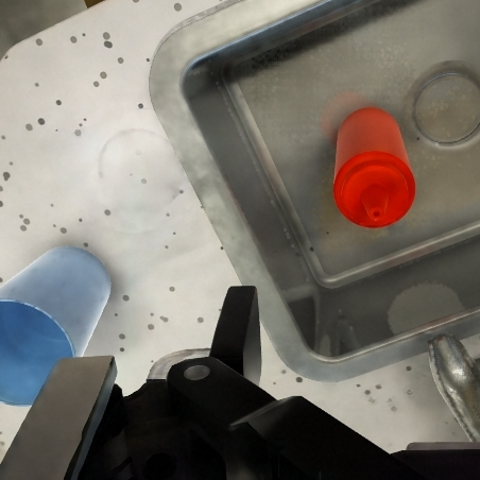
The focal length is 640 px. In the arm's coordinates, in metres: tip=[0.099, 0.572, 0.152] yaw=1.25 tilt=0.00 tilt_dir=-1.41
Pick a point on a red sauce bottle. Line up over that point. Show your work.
Red sauce bottle: pixel (367, 135)
Where the gripper would land: (382, 179)
Offset right in the image ≈ -0.003 m
Offset up in the image ≈ 0.012 m
Image right, in the arm's axes = (cos(yaw), sin(yaw)) = (cos(1.25), sin(1.25)) = (0.315, 0.949)
Image up, in the arm's axes = (-sin(yaw), cos(yaw)) = (-0.949, 0.315)
Move = offset right * image right + offset up * image up = -0.003 * (0.315, 0.949) + 0.012 * (-0.949, 0.315) = (-0.012, 0.001) m
Goal = tip + move = (0.099, 0.572) + (-0.012, 0.001) = (0.087, 0.573) m
Length of the move = sqrt((-0.012)^2 + 0.001^2) = 0.012 m
Lined up before moving (within 0.02 m)? 0.012 < 0.02, so yes
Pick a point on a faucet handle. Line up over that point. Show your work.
Faucet handle: pixel (468, 383)
Where the gripper would land: (382, 179)
Offset right in the image ≈ 0.038 m
Offset up in the image ≈ -0.092 m
Image right, in the arm's axes = (cos(yaw), sin(yaw)) = (cos(1.25), sin(1.25)) = (0.315, 0.949)
Image up, in the arm's axes = (-sin(yaw), cos(yaw)) = (-0.949, 0.315)
Move = offset right * image right + offset up * image up = 0.038 * (0.315, 0.949) + (-0.092) * (-0.949, 0.315) = (0.099, 0.007) m
Goal = tip + move = (0.099, 0.572) + (0.099, 0.007) = (0.198, 0.579) m
Length of the move = sqrt(0.099^2 + 0.007^2) = 0.099 m
Lined up before moving (within 0.02 m)? 0.099 >= 0.02, so no
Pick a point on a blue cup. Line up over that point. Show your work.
Blue cup: pixel (52, 303)
Where the gripper would land: (382, 179)
Offset right in the image ≈ -0.132 m
Offset up in the image ≈ -0.035 m
Image right, in the arm's axes = (cos(yaw), sin(yaw)) = (cos(1.25), sin(1.25)) = (0.315, 0.949)
Image up, in the arm's axes = (-sin(yaw), cos(yaw)) = (-0.949, 0.315)
Move = offset right * image right + offset up * image up = -0.132 * (0.315, 0.949) + (-0.035) * (-0.949, 0.315) = (-0.008, -0.136) m
Goal = tip + move = (0.099, 0.572) + (-0.008, -0.136) = (0.091, 0.436) m
Length of the move = sqrt((-0.008)^2 + (-0.136)^2) = 0.136 m
Lined up before moving (within 0.02 m)? 0.136 >= 0.02, so no
